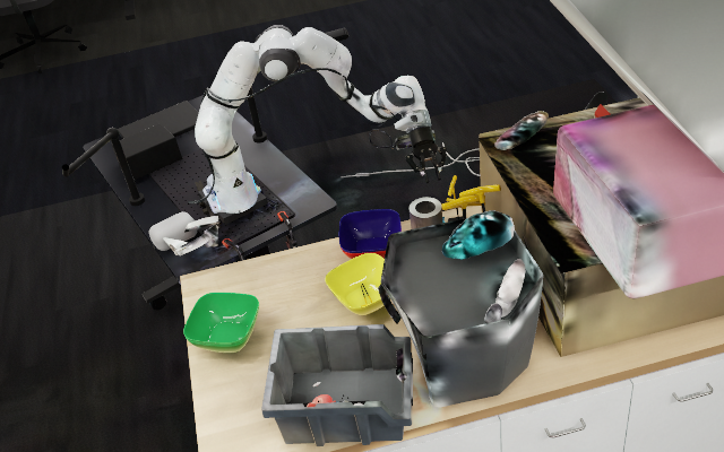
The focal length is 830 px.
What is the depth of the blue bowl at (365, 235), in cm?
263.5
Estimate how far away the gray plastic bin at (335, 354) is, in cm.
207.5
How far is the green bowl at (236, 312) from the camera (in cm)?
237.9
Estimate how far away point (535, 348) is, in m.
2.287
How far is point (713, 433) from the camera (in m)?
2.470
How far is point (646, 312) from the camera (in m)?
2.215
